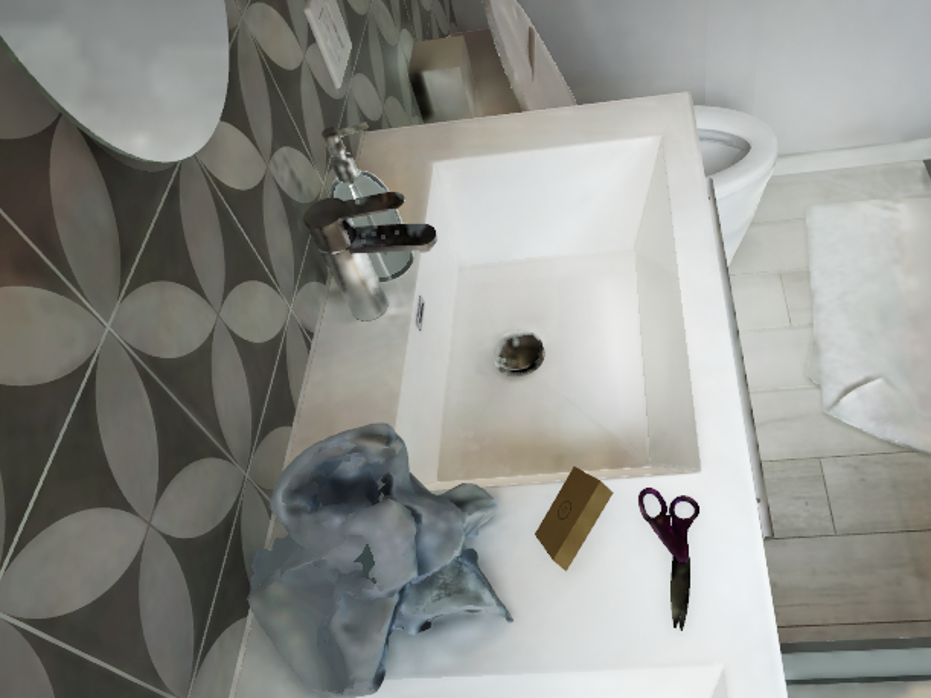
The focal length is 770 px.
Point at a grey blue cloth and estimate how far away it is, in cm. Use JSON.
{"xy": [317, 613], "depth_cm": 71.4}
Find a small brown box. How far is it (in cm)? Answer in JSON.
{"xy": [566, 531], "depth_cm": 70.2}
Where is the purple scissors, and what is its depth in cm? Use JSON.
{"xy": [681, 596], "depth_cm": 68.3}
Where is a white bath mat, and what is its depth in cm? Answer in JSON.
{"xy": [913, 336], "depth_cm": 189.5}
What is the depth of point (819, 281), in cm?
203.5
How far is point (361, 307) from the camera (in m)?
0.934
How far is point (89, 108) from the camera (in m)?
0.559
